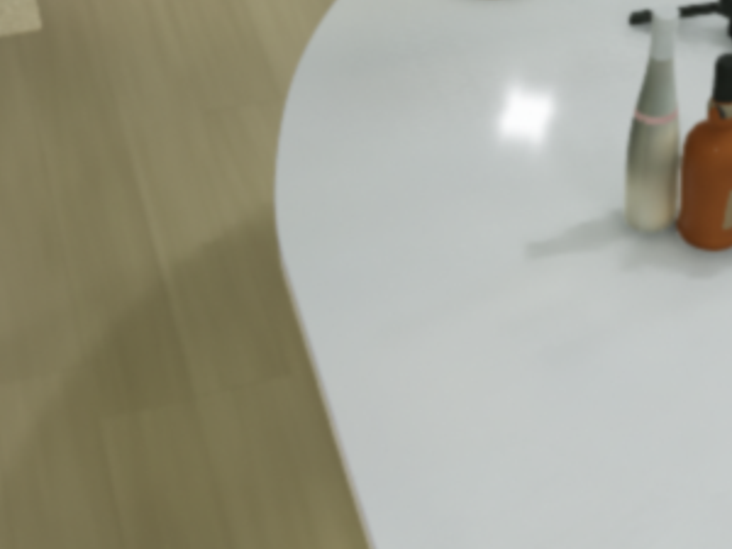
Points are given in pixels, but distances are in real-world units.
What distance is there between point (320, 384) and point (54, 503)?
4.115 ft

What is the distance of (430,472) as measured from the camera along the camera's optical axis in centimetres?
196.2

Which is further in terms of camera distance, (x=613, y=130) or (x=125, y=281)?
(x=125, y=281)

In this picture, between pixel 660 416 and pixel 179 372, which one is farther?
pixel 179 372

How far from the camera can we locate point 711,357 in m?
2.074

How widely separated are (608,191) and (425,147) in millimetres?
257

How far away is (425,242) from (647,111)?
32.4 cm

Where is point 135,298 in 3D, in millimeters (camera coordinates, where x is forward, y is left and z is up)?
(3615, 460, -49)

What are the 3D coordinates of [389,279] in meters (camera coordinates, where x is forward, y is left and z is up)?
(2.206, -0.028, -0.006)

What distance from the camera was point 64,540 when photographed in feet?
10.315

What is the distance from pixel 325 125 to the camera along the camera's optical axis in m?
2.452

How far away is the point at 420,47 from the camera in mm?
2584

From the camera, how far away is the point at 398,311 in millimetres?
2161

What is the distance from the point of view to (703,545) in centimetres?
186.5

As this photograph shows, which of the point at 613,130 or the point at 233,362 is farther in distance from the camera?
the point at 233,362

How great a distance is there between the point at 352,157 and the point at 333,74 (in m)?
0.197

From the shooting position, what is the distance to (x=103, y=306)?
11.821ft
